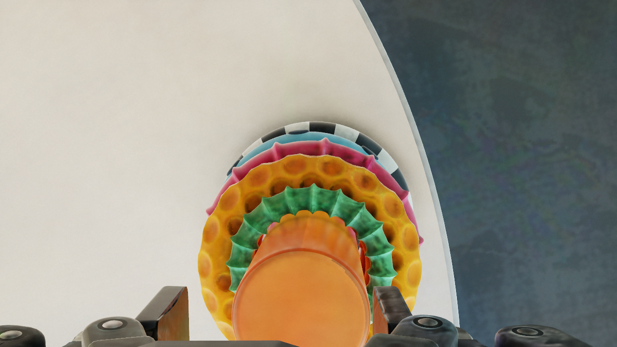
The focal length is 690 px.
distance left right from fingers to the green ring seen at column 326, row 202?
14 mm right.
Tell me the up/down offset of the green ring seen at column 326, row 202 relative to the end effector's line of sight in the wrist image.
23 mm up.
Hey, is the hand aimed at the spot at column 109, row 218 to within about 50 mm? Reply YES or NO.
NO.
Where does the spot at column 240, row 236 lie vertically with respect to the gripper's line of approach, according to the wrist camera?
10 mm up.
What is the lateral distance, with direction, from the gripper tips to the spot at column 240, row 236?
17 mm left.
